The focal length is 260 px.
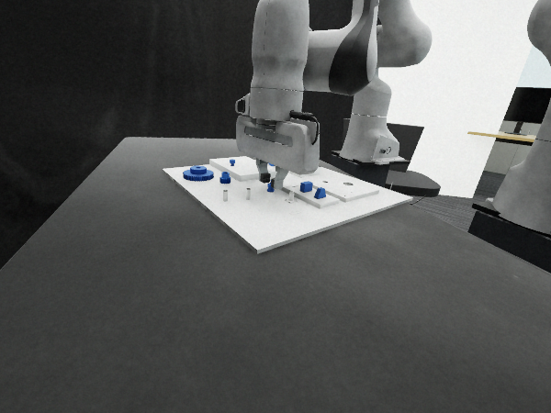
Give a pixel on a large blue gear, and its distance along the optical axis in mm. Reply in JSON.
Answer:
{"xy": [201, 173], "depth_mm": 532}

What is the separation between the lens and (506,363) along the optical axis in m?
0.204

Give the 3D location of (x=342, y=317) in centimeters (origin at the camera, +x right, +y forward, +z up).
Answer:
(6.0, 23.4, -9.8)

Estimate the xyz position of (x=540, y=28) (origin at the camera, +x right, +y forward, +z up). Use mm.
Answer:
(423, 415, 285)

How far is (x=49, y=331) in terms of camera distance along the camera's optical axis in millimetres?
196

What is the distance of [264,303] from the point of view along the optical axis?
241 millimetres

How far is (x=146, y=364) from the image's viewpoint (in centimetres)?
18.0

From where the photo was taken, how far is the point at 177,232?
345 mm

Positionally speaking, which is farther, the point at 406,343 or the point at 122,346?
the point at 406,343

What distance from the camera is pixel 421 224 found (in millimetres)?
431

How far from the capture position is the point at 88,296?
0.758 feet

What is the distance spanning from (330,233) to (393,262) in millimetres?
91

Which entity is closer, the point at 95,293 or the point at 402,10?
the point at 95,293

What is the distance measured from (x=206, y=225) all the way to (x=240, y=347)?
202mm

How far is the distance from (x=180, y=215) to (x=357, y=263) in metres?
0.260

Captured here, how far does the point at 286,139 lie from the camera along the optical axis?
0.413 metres

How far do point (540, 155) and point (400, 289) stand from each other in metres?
0.387

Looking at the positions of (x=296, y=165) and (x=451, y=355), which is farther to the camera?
(x=296, y=165)
